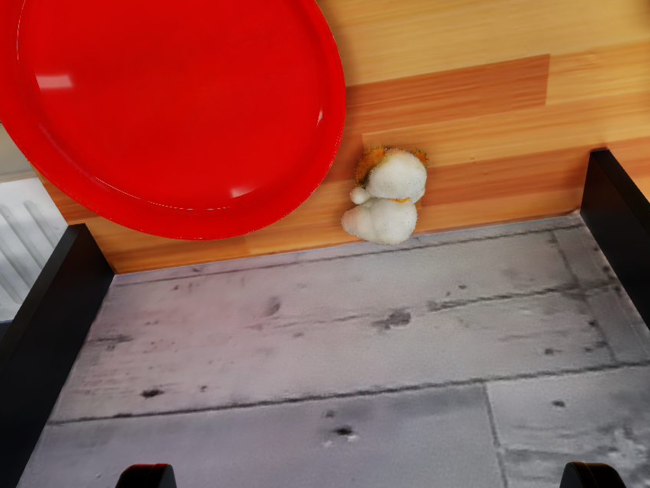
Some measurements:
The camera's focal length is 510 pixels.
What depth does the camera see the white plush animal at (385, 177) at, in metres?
around 0.281 metres
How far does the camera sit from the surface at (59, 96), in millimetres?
around 285 millimetres
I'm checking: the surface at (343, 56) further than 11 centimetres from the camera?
yes
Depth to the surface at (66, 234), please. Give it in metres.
around 0.338 metres
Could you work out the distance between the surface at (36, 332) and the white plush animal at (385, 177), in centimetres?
around 21.0 centimetres
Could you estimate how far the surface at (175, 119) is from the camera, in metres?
around 0.290 metres
